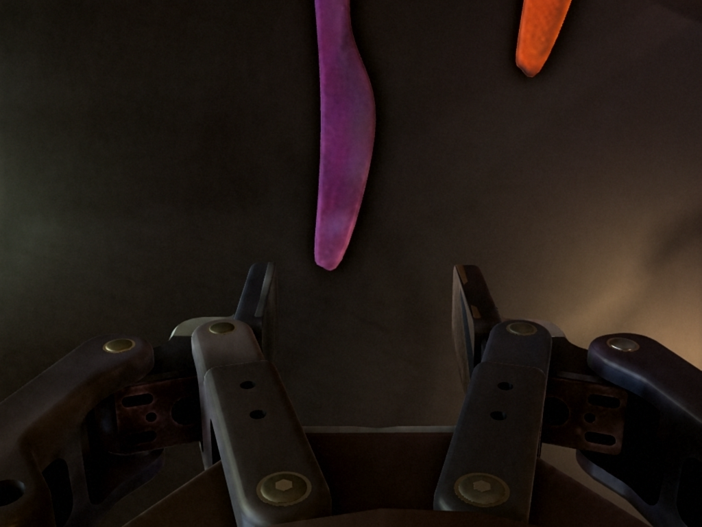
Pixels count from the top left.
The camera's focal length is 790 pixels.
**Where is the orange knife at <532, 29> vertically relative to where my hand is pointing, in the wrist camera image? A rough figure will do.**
up 2 inches

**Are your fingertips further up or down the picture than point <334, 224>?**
down

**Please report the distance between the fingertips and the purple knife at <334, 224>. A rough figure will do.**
4 inches

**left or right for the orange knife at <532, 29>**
right

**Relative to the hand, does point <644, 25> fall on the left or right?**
right

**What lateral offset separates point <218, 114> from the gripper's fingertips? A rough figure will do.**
left 2 inches

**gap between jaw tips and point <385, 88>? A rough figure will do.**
5 inches

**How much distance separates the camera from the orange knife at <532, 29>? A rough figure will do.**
11 inches

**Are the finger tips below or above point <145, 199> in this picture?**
below

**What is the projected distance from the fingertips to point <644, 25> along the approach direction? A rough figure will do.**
5 inches

